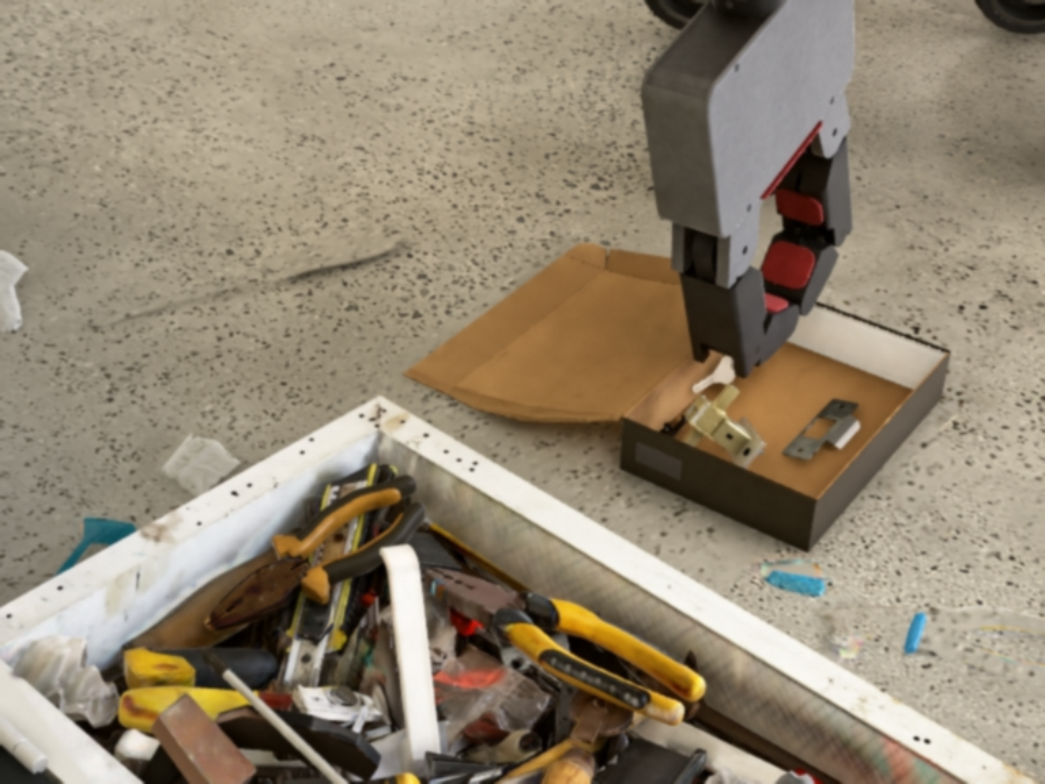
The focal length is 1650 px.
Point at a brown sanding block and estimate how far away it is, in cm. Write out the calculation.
Pixel: (200, 737)
Opposite edges: (179, 769), (222, 731)
Span in pixels = sqrt((222 - 179)**2 + (769 - 731)**2) = 57 px
Physical span ~ 2.6 cm
Depth = focal length * physical span / span in pixels = 1650 * 2.6 / 57 = 75.3 cm
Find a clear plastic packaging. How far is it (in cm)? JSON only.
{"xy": [504, 688], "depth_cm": 85.7}
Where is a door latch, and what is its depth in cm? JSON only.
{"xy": [742, 440], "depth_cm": 106.2}
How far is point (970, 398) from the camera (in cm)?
115.9
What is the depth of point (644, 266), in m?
1.272
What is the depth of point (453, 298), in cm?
125.1
